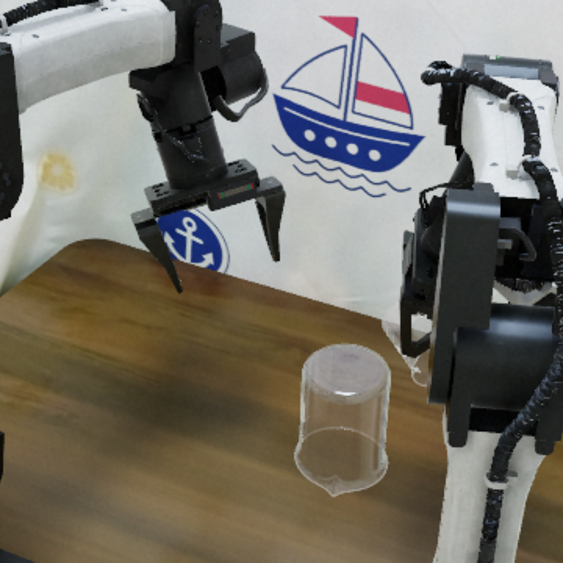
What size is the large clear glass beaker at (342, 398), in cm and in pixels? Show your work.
Real size ≈ 15.1 cm
Opposite edges: (339, 494), (345, 344)
Size in pixels = √((345 - 339)² + (494 - 344)²) = 150 px
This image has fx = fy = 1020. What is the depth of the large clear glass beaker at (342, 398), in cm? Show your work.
Depth = focal length × real size / size in pixels = 1020 × 15.1 / 150 = 102.7 cm
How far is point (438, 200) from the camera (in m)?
0.83
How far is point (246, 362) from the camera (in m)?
1.18
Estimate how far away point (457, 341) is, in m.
0.56
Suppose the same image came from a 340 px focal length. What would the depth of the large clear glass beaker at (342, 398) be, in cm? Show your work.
Depth = focal length × real size / size in pixels = 340 × 15.1 / 150 = 34.2 cm
